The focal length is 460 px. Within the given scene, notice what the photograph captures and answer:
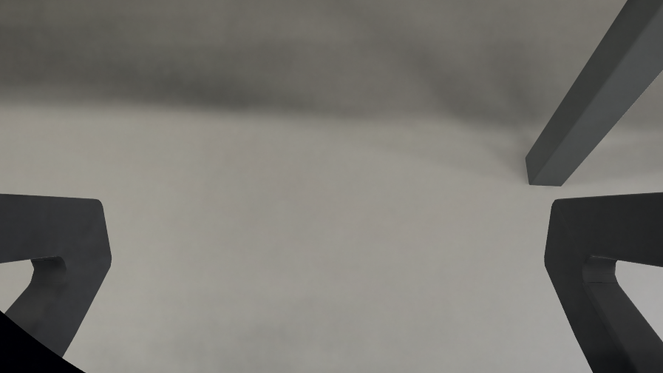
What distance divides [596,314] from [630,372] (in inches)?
0.40

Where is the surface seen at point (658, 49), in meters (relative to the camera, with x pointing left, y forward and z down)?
(-0.255, 0.352, -0.106)

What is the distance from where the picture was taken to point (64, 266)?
0.08 meters

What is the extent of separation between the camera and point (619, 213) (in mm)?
68

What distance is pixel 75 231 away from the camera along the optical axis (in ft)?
0.28

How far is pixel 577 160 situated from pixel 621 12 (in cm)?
17.8

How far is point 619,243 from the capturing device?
2.68 inches

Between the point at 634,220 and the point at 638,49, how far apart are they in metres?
0.37

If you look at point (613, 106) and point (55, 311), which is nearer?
point (55, 311)

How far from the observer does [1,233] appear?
0.07 metres

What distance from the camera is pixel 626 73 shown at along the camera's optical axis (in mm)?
378

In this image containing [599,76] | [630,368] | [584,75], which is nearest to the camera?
[630,368]

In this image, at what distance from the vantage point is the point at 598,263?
0.08 meters

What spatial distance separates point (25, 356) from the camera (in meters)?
0.01

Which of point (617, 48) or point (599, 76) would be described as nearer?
point (617, 48)

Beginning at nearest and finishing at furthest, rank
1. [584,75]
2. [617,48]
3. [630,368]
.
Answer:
[630,368], [617,48], [584,75]

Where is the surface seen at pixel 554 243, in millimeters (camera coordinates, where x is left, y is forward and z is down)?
(-44, 89, 11)

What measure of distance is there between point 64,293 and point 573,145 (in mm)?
498

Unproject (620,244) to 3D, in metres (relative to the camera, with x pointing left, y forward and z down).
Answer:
(-0.043, 0.068, 0.009)

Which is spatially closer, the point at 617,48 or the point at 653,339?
the point at 653,339

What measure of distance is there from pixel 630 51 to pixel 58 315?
414mm

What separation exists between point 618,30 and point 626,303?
1.245 feet

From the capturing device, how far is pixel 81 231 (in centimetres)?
8.6
